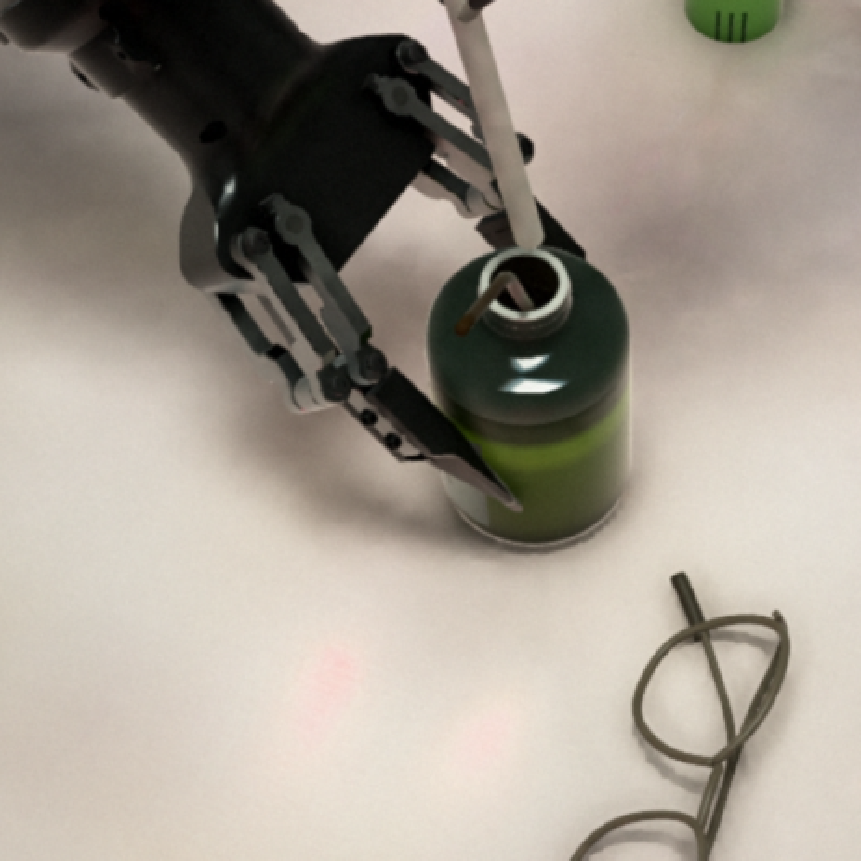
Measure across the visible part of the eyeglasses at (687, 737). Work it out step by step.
Actual size ≈ 3.2 cm
Opposite edges: (634, 718), (739, 756)
Apparent size = √((739 - 634)² + (756 - 718)²) = 112 px
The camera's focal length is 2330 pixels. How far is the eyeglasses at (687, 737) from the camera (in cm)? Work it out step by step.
Depth = focal length × actual size / apparent size = 2330 × 3.2 / 112 = 66.6 cm
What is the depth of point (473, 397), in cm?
65.0
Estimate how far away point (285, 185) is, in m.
0.64
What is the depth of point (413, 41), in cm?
66.0
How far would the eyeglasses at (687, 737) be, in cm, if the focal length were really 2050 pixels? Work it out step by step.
Depth = focal length × actual size / apparent size = 2050 × 3.2 / 112 = 58.6 cm
